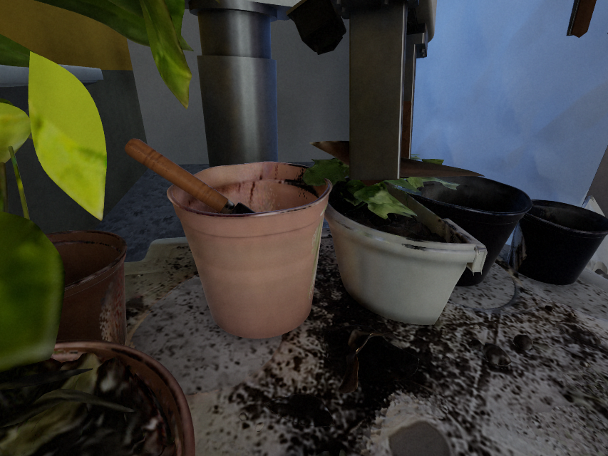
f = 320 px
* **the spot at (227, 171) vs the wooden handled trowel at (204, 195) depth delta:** 73 mm
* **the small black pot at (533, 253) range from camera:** 376 mm
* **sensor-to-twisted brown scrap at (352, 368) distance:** 253 mm
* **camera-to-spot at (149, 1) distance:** 102 mm
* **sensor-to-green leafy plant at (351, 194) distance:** 292 mm
